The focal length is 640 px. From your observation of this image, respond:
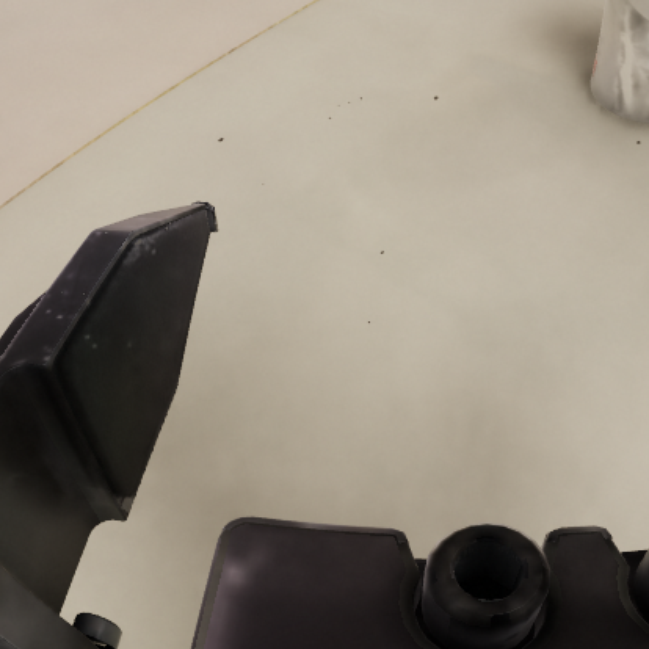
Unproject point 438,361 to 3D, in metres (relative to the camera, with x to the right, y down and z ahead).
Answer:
(0.037, 0.013, 0.211)

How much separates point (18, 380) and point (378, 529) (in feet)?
0.151

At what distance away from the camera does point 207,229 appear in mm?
107

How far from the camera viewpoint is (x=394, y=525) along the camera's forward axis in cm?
18.3

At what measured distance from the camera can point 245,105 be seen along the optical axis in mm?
303

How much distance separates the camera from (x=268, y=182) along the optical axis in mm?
270

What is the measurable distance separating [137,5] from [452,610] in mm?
443

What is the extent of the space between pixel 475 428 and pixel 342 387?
0.147 ft

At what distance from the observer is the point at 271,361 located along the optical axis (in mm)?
220

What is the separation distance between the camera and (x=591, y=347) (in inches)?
8.06

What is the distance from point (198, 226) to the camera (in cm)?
10.2

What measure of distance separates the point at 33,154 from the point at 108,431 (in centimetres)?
27.6

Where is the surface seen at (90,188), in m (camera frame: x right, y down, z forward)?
(-0.110, -0.058, 0.282)

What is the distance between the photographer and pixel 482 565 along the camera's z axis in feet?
0.094

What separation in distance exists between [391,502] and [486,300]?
8.0 centimetres

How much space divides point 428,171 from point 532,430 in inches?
4.81

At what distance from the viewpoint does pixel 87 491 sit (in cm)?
7.5

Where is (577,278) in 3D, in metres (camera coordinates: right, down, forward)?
(0.092, -0.015, 0.221)
